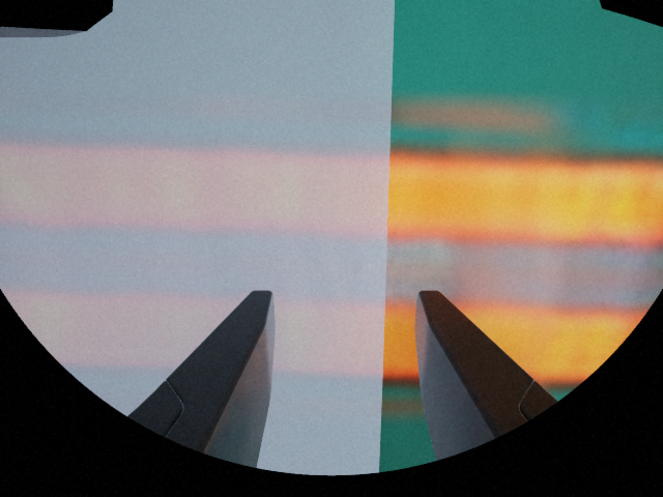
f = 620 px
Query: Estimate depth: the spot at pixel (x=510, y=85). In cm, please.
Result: 13 centimetres
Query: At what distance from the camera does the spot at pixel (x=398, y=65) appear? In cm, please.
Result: 12 centimetres
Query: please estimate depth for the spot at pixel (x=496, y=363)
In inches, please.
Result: 4 inches
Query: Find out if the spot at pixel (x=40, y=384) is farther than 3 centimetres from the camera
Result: No
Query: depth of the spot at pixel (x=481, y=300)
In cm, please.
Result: 14 centimetres
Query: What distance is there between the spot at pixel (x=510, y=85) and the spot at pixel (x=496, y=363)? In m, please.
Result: 0.06 metres
